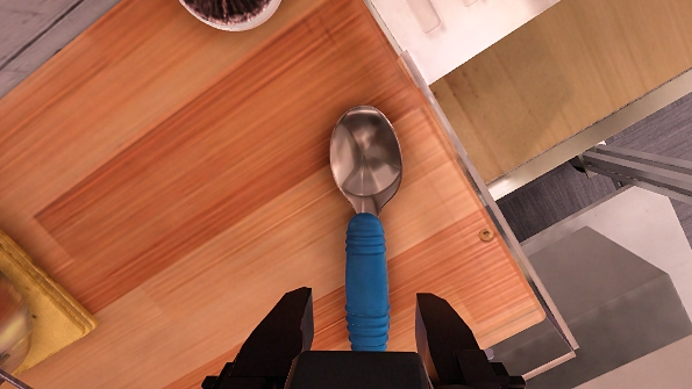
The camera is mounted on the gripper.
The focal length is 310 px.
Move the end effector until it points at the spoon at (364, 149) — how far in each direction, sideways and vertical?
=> Getting the TCP in line with the spoon takes 0.1 centimeters left and 7.0 centimeters up.
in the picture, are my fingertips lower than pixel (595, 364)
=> No.
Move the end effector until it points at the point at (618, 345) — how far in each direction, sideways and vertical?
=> Getting the TCP in line with the point at (618, 345) takes 31.7 centimeters right and 20.5 centimeters down.
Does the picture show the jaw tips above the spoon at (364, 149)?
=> No.
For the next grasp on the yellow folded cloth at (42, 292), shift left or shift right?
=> Horizontally, the yellow folded cloth is offset from the gripper to the left.
